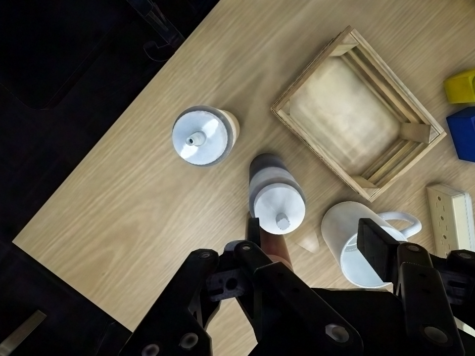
**Give me the longest visible dimension of the wooden basket at column 375, row 115. Answer in metres.**
It comes to about 0.163 metres.

**Out of the sauce bottle at column 264, row 175 and the white power strip, which is closer in?**
It looks like the sauce bottle is nearer.

